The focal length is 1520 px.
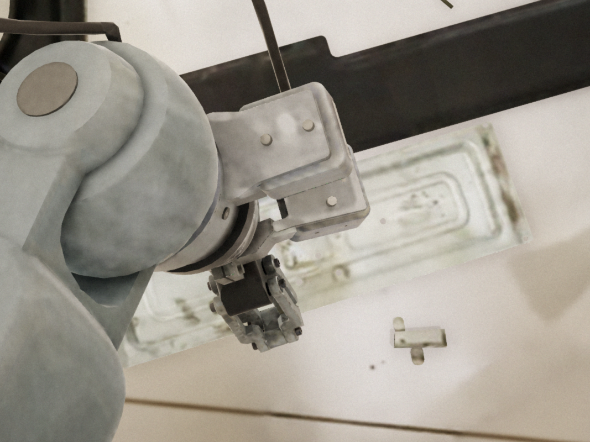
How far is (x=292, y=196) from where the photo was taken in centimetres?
77.2

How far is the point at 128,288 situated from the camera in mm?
630

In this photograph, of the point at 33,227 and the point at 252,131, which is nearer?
the point at 33,227

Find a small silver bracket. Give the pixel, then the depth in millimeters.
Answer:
[415,342], 910 millimeters

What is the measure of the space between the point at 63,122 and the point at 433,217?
0.378 metres

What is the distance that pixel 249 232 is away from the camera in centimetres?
74.8

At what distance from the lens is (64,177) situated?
1.903 feet

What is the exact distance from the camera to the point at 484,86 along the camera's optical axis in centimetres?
94.7

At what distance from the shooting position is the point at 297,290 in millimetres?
911

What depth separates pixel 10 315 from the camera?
1.780 feet

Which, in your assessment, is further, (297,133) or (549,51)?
(549,51)

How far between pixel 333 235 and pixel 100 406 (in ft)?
1.141

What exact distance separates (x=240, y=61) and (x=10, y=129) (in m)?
0.377

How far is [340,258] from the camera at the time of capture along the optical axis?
913 mm

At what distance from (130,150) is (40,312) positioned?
3.05 inches

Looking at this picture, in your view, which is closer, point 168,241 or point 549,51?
point 168,241

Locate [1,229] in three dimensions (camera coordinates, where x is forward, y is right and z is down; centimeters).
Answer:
(56.9, -11.0, 0.3)

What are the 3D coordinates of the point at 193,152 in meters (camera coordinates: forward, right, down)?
(0.608, -0.041, -0.028)
